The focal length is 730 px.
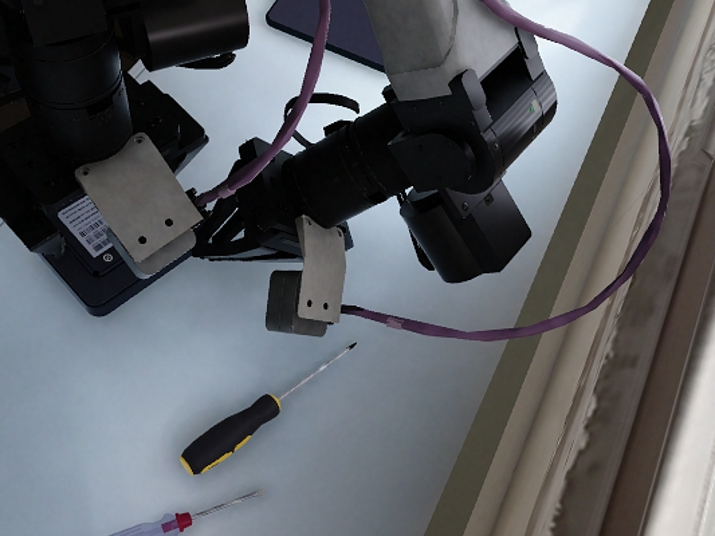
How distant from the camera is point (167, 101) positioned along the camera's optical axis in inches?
20.21

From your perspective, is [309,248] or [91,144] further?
[309,248]

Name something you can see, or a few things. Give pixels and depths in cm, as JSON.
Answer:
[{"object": "clear handled screwdriver", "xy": [161, 527], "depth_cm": 46.2}, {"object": "yellow black screwdriver", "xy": [200, 452], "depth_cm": 47.8}]

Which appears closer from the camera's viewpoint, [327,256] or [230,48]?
[230,48]

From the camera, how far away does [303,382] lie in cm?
52.7

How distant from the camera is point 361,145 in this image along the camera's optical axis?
0.46 meters

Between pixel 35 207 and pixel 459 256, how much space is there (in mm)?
275

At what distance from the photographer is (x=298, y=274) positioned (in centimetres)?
47.2

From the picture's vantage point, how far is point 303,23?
2.292ft

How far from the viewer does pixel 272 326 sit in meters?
0.48

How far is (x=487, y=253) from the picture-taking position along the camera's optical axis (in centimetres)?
47.2

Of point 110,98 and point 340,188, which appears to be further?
point 340,188

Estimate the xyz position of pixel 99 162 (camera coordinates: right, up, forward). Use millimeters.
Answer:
(-159, 65, 450)

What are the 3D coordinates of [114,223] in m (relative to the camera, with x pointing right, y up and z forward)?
(-0.148, 0.027, 0.441)

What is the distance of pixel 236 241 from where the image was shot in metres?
0.51

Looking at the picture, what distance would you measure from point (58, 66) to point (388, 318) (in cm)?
25.5

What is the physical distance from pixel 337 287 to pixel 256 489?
146mm

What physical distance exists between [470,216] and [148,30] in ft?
0.71
